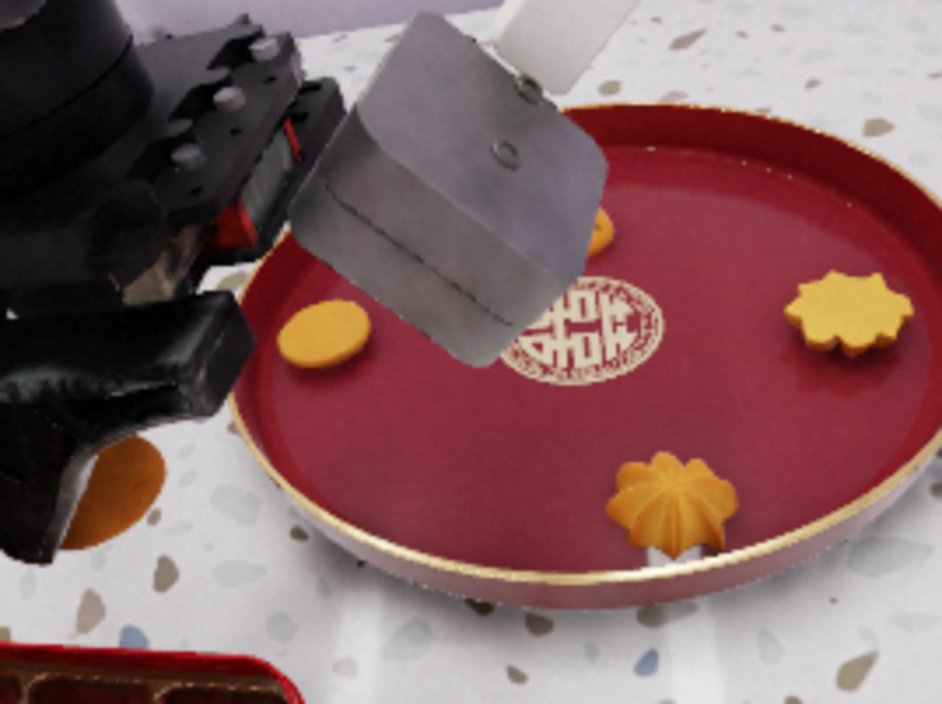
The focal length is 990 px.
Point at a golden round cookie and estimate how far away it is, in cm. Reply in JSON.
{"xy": [320, 334], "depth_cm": 44.3}
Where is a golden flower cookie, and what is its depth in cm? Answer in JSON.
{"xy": [828, 316], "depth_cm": 38.2}
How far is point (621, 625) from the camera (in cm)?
32.8
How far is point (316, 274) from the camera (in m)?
0.493
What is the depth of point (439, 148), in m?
0.142
